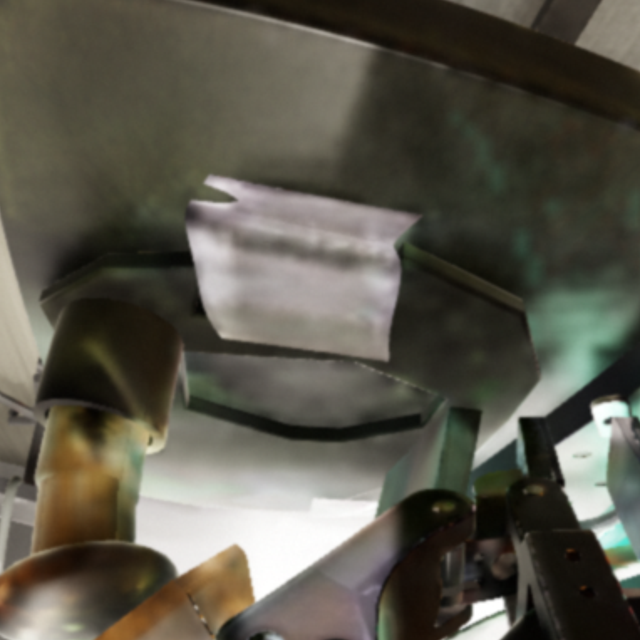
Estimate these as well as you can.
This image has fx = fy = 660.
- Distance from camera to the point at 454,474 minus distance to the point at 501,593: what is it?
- The gap is 50 millimetres.
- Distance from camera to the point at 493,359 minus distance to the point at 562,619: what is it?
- The gap is 76 millimetres.
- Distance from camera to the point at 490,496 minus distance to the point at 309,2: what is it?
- The gap is 42 millimetres.
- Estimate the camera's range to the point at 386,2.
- It's about 93 millimetres away.
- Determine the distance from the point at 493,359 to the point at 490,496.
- My estimate is 36 millimetres.
